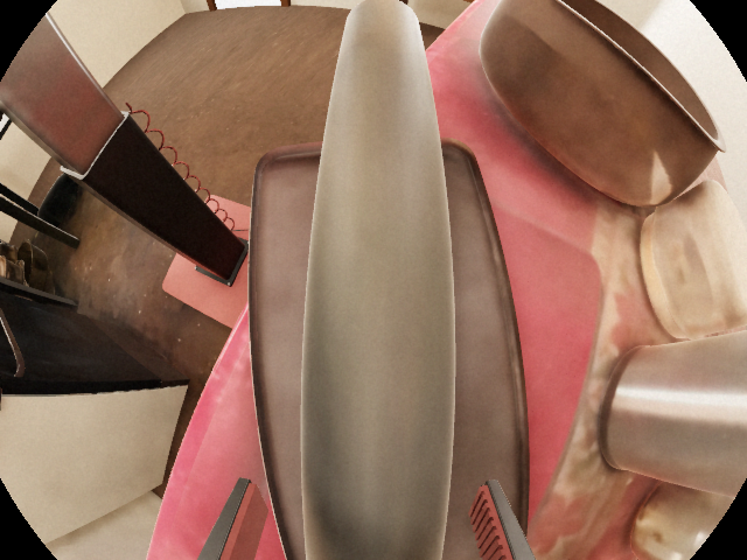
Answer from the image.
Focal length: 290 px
What left-right shift would put the TCP in line with the long grey tube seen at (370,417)? Don't use digits. right one millimetre
Which way should I jog the tool to line it up with the brown pot seen at (654,153), left or right? right
What's the approach distance from the fingertips to the brown pot seen at (654,153)? Don't use digits. one hundred twelve millimetres
What's the fingertip-to-target distance if the target is the cream rounded block seen at (699,235)? Don't use digits. three hundred fifty-four millimetres
Lateral offset direction of the surface at (549,237) relative to the TCP: left or right? right
Tell me how far the end effector's fingertips are from the surface at (377,91). Don't use digits. two hundred three millimetres
Please report the distance between the fingertips and the surface at (477,76). Don't use digits. four hundred thirty-three millimetres
